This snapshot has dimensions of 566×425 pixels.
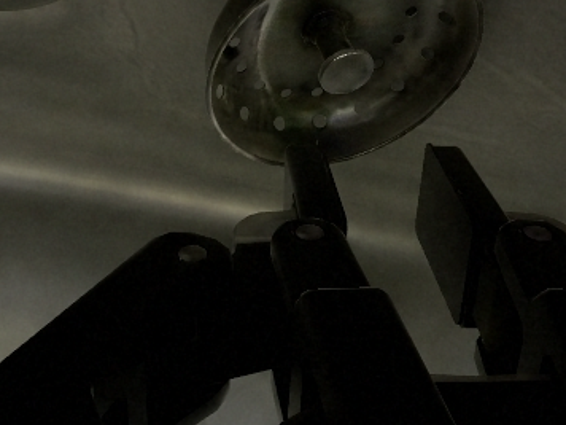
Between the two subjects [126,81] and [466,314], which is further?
[126,81]

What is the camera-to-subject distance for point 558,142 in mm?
290

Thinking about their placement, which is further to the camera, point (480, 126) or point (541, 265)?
point (480, 126)

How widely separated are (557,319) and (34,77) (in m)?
0.248

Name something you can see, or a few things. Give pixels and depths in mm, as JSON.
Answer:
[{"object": "metal sink strainer", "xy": [296, 2], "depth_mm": 216}]

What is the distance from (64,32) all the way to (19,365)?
21.2cm

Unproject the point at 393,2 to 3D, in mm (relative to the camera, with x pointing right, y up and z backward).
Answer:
(31, 60, -227)

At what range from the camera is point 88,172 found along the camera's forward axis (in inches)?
12.97

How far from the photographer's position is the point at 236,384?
30.9 centimetres

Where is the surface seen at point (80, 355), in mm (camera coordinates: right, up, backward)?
(-25, -17, -97)

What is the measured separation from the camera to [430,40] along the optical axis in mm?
239

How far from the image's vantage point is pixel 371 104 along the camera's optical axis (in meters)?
0.252

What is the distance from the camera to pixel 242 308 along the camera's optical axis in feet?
0.391

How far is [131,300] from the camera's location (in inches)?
4.25

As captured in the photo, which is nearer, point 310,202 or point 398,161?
point 310,202

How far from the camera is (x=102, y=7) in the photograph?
0.267 metres

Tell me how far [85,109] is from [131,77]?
2.9cm

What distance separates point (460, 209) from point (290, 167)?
0.033 meters
